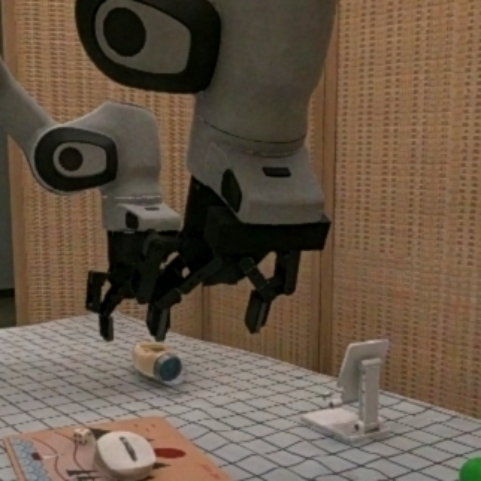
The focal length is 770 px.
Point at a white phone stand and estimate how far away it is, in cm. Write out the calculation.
Position in the image: (353, 378)
Edge pixels: (345, 354), (345, 440)
Size in the image = 440 - 354 = 86 px
Real size ≈ 10.8 cm
Distance = focal length · real size / size in the image = 770 · 10.8 / 86 = 96.7 cm
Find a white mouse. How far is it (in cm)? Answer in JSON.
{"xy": [127, 463], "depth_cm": 81.5}
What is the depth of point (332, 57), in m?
1.52
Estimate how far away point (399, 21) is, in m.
1.41
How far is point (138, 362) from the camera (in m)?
1.27
